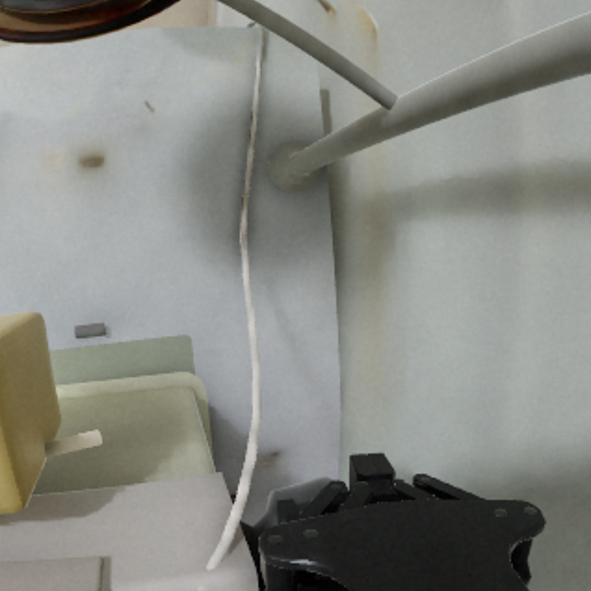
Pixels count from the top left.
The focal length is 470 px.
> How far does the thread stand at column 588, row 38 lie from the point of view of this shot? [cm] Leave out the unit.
9
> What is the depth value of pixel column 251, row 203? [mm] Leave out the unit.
340
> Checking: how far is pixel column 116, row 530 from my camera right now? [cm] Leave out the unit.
16
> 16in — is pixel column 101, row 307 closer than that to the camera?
yes
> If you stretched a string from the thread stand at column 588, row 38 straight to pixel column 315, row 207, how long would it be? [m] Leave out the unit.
0.27
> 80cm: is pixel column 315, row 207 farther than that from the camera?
no
